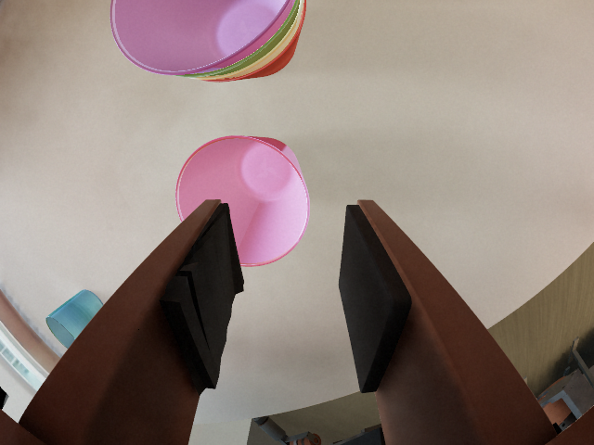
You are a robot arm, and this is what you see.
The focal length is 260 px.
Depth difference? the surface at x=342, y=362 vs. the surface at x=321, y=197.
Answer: approximately 94mm
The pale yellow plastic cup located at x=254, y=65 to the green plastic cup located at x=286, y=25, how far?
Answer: approximately 23mm
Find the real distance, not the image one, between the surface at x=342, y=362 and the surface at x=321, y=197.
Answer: approximately 231mm
